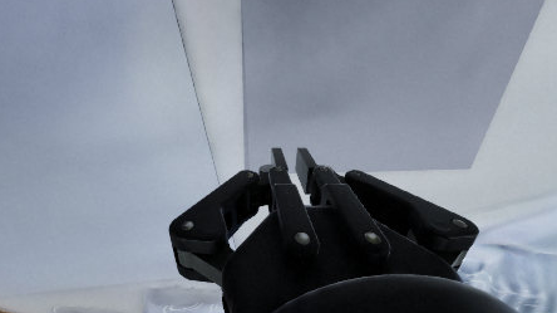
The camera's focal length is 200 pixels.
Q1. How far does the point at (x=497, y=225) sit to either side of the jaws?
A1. 38.1 centimetres to the right

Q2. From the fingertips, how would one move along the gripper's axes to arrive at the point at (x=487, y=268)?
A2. 31.7 centimetres to the right; 20.6 centimetres down; 4.2 centimetres forward

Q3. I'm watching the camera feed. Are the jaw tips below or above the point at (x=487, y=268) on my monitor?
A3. Above

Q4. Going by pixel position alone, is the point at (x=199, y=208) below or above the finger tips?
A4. Below

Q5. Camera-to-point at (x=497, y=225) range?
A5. Around 33.5 centimetres

